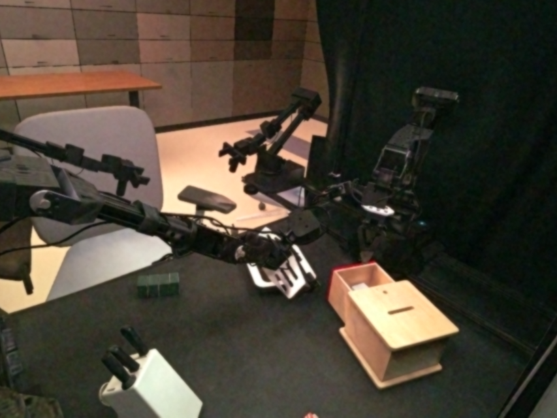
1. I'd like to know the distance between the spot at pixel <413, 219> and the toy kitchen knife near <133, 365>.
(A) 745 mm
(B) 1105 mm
(A) 745 mm
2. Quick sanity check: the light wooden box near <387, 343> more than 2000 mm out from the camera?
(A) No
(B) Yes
(A) No
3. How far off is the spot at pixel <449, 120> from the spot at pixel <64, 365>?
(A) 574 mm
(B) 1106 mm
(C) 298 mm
(B) 1106 mm
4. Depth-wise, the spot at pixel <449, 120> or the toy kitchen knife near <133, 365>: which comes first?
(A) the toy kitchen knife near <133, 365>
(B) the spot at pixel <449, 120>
(A) the toy kitchen knife near <133, 365>
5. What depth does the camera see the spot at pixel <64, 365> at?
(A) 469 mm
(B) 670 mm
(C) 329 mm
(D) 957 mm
(B) 670 mm
